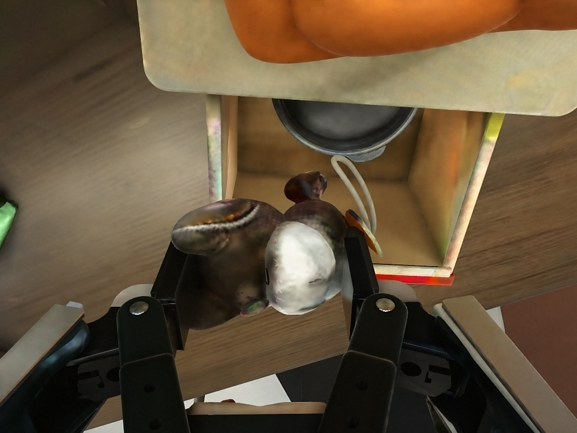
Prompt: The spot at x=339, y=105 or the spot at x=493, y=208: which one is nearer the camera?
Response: the spot at x=339, y=105

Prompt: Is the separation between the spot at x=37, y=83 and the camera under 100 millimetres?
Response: no

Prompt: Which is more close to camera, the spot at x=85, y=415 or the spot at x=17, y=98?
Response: the spot at x=85, y=415

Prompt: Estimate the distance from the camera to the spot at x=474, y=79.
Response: about 154 millimetres

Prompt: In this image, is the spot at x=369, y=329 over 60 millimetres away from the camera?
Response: yes

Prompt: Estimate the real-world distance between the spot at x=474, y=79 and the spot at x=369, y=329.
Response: about 92 millimetres

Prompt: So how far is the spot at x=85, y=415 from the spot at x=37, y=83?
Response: about 212 millimetres

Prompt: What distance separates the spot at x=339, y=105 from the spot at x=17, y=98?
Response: about 192 millimetres

